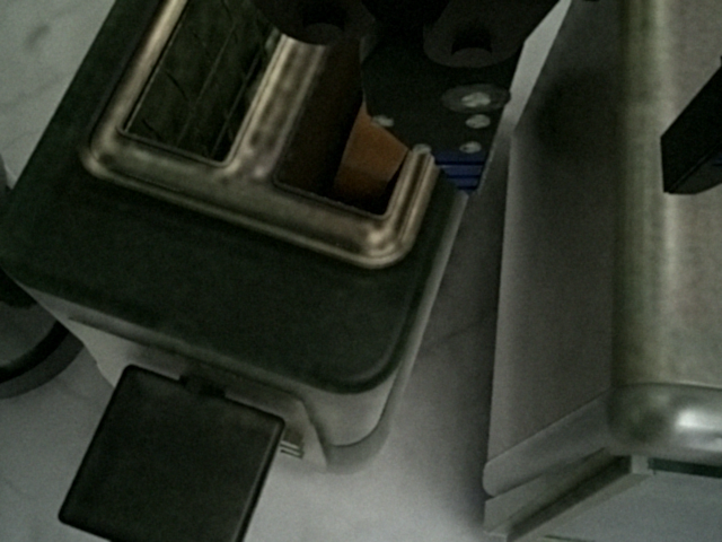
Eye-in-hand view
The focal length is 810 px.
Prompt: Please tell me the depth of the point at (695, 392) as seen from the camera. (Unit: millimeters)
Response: Estimated at 207 millimeters.

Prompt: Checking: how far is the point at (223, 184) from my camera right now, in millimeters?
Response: It's 248 millimeters away.

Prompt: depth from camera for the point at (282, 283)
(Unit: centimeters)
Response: 23.9 centimeters, roughly.

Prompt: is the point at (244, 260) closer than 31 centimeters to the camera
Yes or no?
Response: Yes

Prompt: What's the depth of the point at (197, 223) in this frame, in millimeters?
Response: About 245 millimeters.

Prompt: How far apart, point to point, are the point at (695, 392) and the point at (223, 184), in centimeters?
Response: It's about 14.6 centimeters.

